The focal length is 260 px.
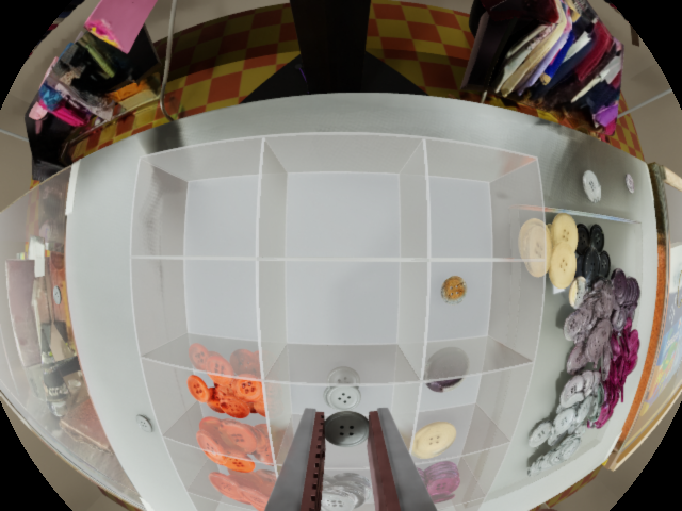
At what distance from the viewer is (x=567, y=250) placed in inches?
4.65

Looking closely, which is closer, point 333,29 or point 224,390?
point 224,390

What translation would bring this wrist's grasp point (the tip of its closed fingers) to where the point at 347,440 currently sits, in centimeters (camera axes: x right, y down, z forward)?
(0.1, 0.4, 0.1)

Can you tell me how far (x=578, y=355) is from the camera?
0.12 m

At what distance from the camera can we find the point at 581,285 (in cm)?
11.4

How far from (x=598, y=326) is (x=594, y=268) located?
1.70 inches

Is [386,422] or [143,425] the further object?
[143,425]

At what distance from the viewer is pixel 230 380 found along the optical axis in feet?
0.37

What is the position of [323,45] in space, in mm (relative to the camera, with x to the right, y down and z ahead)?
(-42, -501, 463)

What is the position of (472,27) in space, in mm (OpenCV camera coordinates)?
(665, -1156, 797)

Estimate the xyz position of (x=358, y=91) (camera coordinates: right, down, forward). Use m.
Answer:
(0.061, -0.567, 0.753)

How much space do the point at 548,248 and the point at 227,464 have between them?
0.24 meters

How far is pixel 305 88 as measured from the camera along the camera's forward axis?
0.82 metres

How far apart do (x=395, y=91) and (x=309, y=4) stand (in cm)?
55.9

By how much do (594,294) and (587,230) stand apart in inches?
1.86

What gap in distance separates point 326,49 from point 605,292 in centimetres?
67.3

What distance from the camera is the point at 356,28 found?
17.27 inches

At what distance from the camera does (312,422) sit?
0.235ft

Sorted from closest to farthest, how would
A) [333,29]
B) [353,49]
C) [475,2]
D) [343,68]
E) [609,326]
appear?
[609,326] → [333,29] → [353,49] → [343,68] → [475,2]

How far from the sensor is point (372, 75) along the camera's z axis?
821 mm

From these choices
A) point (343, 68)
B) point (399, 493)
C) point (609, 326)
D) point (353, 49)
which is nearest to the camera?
point (399, 493)

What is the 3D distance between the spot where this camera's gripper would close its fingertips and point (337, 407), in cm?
4.4

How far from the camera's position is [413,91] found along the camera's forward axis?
82.1cm

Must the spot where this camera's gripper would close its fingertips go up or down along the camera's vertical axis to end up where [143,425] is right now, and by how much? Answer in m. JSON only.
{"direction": "down", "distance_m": 0.072}

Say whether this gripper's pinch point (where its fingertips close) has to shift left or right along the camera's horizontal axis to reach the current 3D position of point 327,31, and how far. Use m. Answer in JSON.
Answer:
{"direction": "left", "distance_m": 0.031}

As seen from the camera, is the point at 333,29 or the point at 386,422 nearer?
the point at 386,422

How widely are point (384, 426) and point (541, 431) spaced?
0.590 ft
